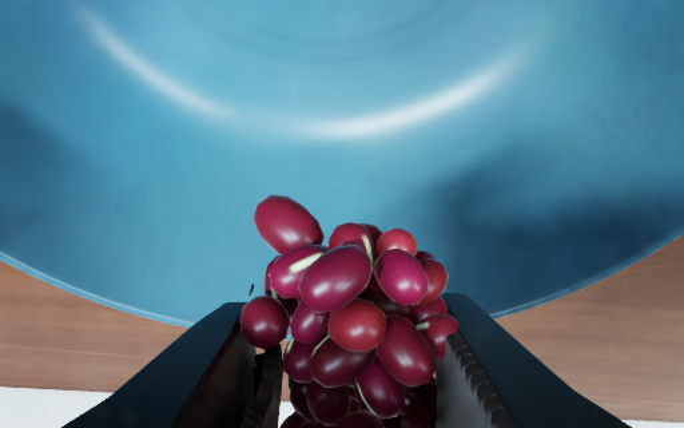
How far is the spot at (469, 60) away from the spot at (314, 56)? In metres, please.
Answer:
About 0.04 metres apart.
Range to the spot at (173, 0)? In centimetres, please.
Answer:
17 centimetres, roughly.
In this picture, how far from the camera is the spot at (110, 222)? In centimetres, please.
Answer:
16 centimetres from the camera.
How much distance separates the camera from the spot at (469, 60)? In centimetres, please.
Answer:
The spot at (469, 60) sits about 18 centimetres away.
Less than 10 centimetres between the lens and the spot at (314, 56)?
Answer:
No.
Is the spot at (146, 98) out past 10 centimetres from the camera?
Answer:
Yes.
